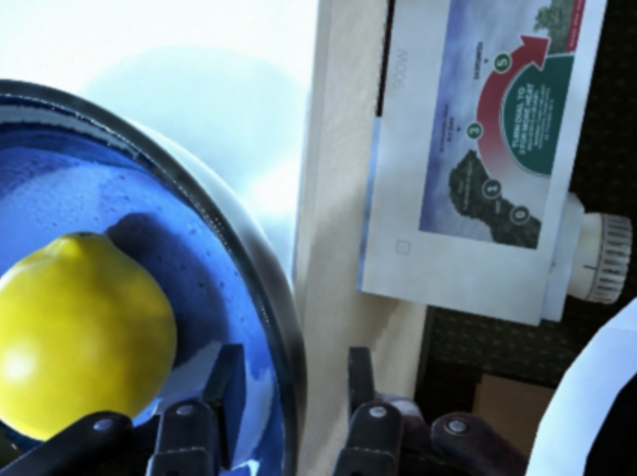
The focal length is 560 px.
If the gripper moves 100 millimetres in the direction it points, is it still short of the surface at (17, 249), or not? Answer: Nope
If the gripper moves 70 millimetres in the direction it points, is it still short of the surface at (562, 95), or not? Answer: Yep
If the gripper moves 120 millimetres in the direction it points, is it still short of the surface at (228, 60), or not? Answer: Nope
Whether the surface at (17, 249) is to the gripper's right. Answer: Nope
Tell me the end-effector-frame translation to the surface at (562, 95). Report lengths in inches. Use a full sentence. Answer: In the gripper's frame, the offset from the fingertips to the surface at (562, 95) is 5.7 inches right, 3.4 inches up and 6.8 inches forward.
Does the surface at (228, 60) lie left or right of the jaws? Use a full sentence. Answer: In the photo, the surface at (228, 60) is found to the left of the gripper.
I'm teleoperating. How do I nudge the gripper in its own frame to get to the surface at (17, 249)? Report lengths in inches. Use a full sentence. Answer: Using the gripper's own axes, the move from the fingertips to the surface at (17, 249) is 4.8 inches left, 1.0 inches up and 2.4 inches forward.
